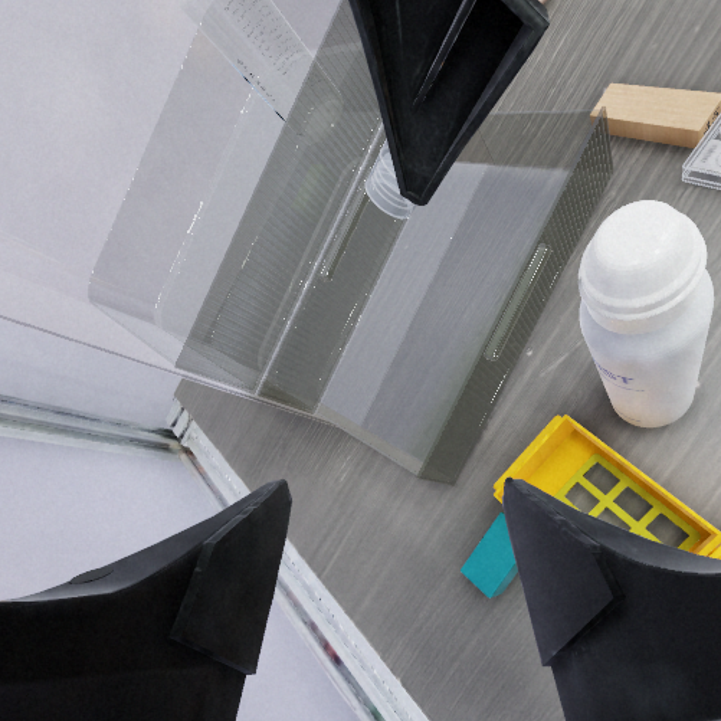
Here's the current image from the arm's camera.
From where the picture was taken, the spot at pixel x=81, y=418 is about 53.7cm away.
The depth of the spot at pixel x=215, y=517 is 10.7cm.
The depth of the white bottle at x=671, y=354 is 12.9cm.
The camera depth at the wooden block at x=645, y=115 is 27.4cm.
From the lens, the spot at pixel x=465, y=700 is about 21.5cm away.
For the spot at pixel x=632, y=445 versus the spot at pixel x=616, y=387, closer to the camera is the spot at pixel x=616, y=387.
The camera sees the spot at pixel x=124, y=698 at a depth of 6.3cm.
